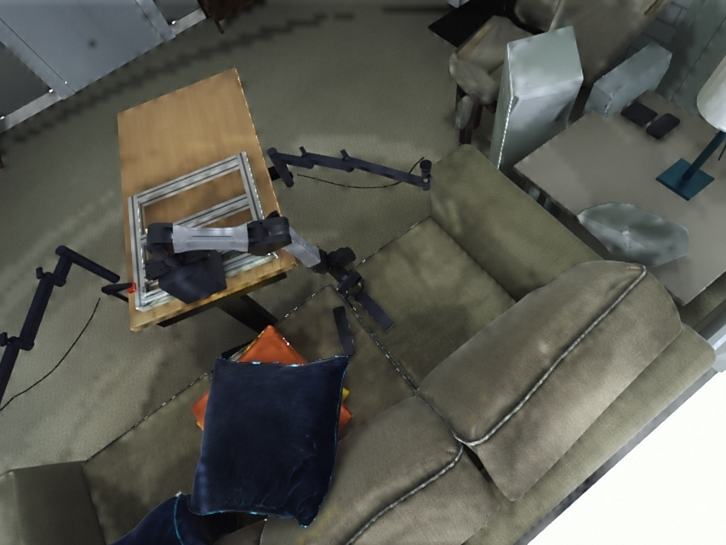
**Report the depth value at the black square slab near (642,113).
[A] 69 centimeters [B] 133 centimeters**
[B] 133 centimeters

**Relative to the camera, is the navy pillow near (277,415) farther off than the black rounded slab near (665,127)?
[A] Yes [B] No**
[B] No

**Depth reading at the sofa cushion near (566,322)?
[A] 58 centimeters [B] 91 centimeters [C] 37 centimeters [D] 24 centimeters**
[B] 91 centimeters

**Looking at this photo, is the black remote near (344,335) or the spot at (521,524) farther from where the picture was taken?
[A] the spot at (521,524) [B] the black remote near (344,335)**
[B] the black remote near (344,335)

